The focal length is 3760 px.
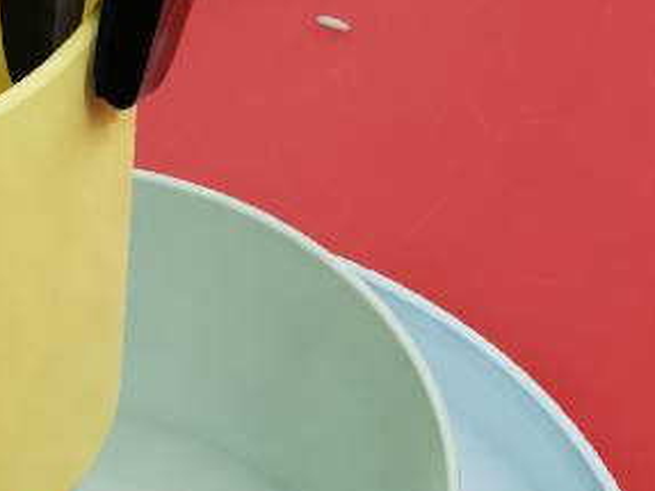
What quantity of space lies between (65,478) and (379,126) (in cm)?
16.7

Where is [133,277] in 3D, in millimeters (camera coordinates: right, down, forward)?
(-27, 4, 514)

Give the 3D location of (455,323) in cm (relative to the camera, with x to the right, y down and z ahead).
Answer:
(1.9, 1.1, 54.4)

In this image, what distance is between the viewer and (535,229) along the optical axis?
589 millimetres

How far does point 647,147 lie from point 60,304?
7.73 inches

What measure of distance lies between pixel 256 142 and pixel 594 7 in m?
0.06

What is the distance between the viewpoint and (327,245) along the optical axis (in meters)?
0.59

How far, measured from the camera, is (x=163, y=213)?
1.663 ft

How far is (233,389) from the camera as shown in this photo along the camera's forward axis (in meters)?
0.52

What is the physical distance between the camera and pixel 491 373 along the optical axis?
1.775 ft

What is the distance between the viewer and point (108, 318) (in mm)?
440

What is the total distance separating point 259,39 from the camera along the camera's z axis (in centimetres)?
62.1

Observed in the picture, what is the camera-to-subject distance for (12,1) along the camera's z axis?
1.284ft

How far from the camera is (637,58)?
2.014 feet

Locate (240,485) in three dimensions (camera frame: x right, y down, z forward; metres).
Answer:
(-0.012, 0.033, 0.522)
